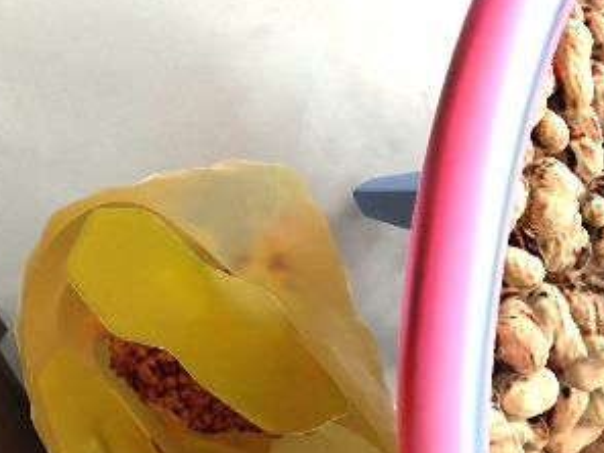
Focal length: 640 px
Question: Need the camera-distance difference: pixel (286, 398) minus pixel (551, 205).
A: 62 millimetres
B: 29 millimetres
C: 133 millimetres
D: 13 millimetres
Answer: C

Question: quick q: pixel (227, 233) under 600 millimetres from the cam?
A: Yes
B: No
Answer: A

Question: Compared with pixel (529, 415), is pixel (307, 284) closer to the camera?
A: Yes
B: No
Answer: B

